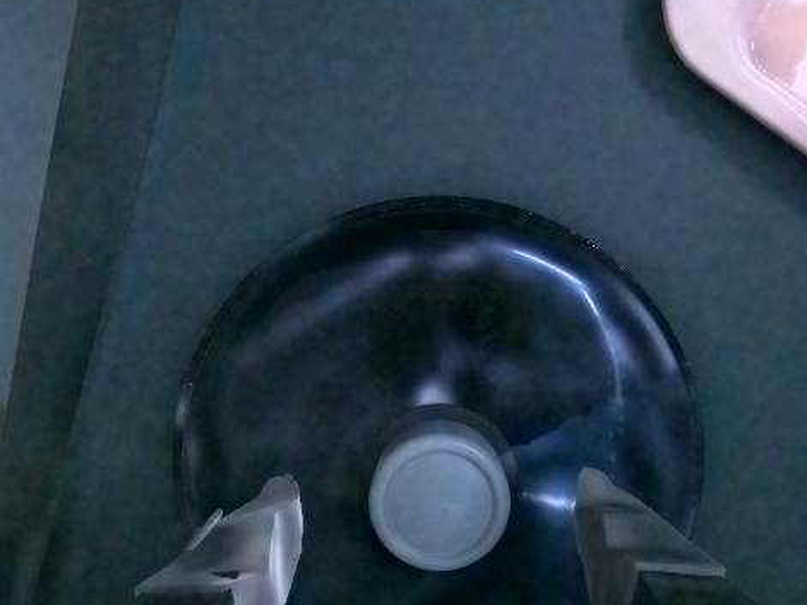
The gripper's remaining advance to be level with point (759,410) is three centimetres.
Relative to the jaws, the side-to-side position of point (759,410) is seven centimetres to the right.
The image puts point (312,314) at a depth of thirteen centimetres.
